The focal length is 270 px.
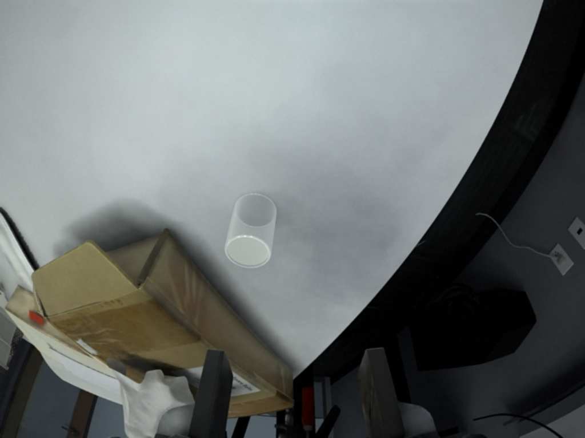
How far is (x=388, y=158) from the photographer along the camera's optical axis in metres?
0.128

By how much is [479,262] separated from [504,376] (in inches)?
21.99

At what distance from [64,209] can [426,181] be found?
0.246 meters

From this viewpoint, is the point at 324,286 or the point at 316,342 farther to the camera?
the point at 316,342

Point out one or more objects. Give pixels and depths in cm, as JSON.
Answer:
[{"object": "clear cylinder", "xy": [245, 219], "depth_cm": 12.3}, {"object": "white paper sheet", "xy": [112, 386], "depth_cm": 32.1}]

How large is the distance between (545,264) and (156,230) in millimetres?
1193

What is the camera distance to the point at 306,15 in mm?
87

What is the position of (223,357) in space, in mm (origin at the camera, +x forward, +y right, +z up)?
(86, -25, -51)

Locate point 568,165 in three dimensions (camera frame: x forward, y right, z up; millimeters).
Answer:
(615, 1074, 210)

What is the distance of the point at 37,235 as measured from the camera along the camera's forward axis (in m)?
0.164

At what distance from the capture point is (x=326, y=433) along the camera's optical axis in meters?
0.374

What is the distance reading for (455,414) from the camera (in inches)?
33.09

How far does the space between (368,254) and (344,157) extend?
7.3 cm

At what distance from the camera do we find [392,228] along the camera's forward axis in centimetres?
15.6

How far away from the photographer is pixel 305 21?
8.9 cm

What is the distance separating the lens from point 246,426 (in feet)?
1.616

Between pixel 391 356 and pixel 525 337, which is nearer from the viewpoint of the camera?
pixel 525 337
